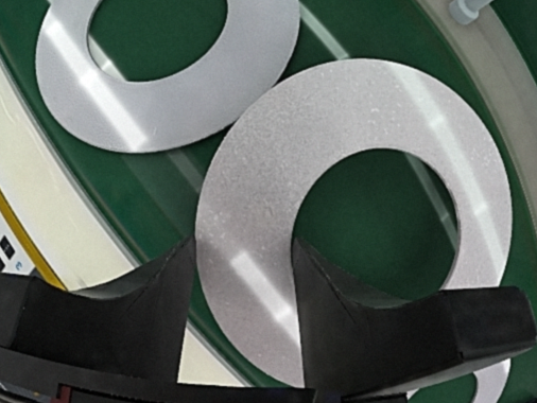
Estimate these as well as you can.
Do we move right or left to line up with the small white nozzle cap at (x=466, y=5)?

Right

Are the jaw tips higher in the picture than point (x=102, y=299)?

Yes

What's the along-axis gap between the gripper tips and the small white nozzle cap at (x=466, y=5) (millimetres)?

Around 147 millimetres

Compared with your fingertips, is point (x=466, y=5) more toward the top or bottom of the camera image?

Top

